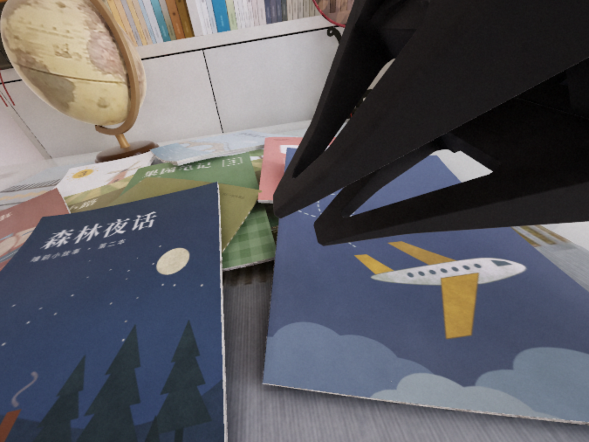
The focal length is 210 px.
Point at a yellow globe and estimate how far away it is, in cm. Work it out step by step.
Location: (92, 75)
Edges: (44, 101), (129, 38)
Apparent span = √((129 - 44)² + (101 - 38)²) = 106 px
True span ≈ 18.3 cm
Distance = focal length · true span / apparent span = 210 · 18.3 / 106 = 36.3 cm
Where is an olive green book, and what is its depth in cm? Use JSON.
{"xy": [230, 220], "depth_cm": 17.2}
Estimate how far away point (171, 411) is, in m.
0.086
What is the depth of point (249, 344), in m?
0.115
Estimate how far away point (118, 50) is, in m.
0.349
